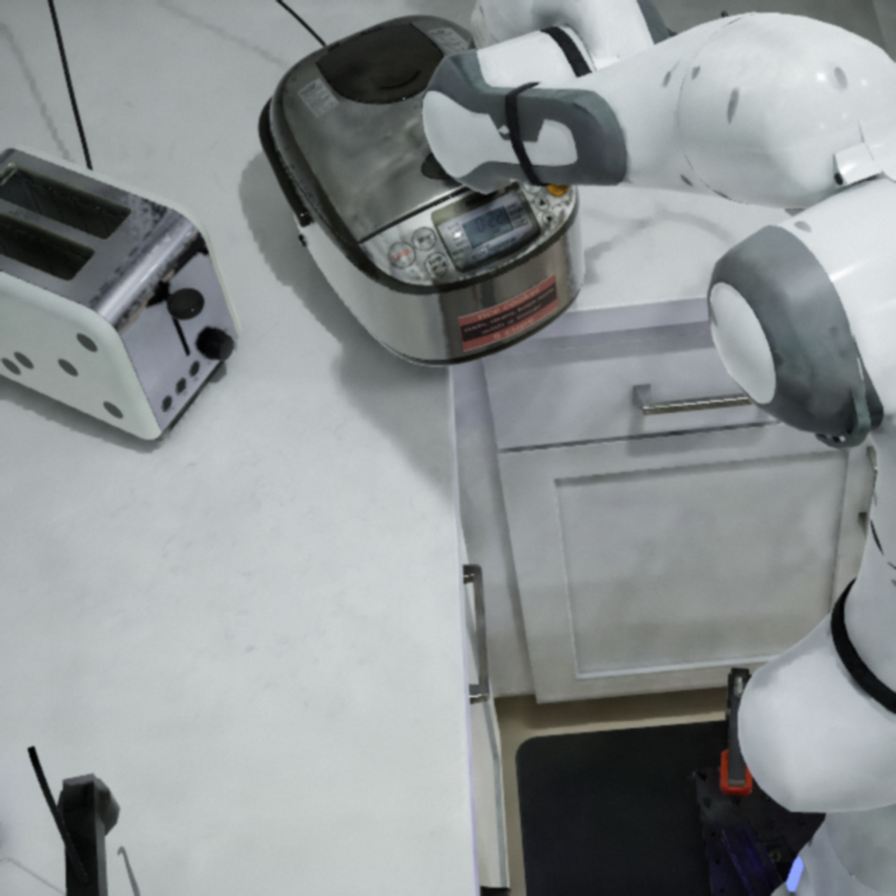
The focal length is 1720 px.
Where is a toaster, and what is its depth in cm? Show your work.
Pixel: (84, 262)
Opposite edges: (60, 400), (141, 189)
Apparent span = sqrt((141 - 60)**2 + (400 - 189)**2) = 226 px
Real span ~ 21.7 cm
Depth = focal length * real span / apparent span = 1720 * 21.7 / 226 = 165.2 cm
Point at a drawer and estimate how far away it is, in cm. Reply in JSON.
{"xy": [476, 576], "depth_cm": 166.2}
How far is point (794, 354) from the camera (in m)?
0.863
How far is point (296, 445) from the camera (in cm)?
159.4
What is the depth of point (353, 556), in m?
1.514
